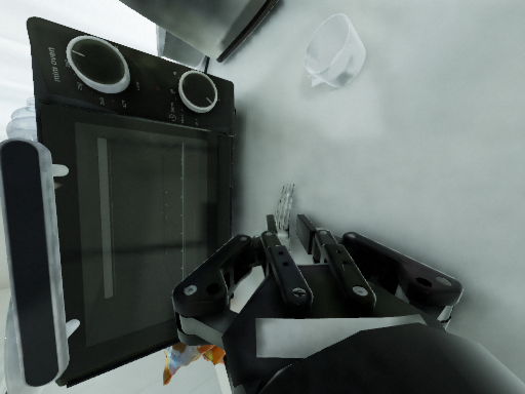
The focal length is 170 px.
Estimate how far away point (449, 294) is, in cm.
7.5
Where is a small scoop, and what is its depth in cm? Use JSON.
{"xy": [340, 57], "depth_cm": 10.8}
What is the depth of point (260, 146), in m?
0.223
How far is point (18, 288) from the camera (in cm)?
13.2
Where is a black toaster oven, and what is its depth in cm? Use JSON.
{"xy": [132, 207], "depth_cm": 19.3}
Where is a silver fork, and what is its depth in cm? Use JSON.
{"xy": [281, 235], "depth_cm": 17.5}
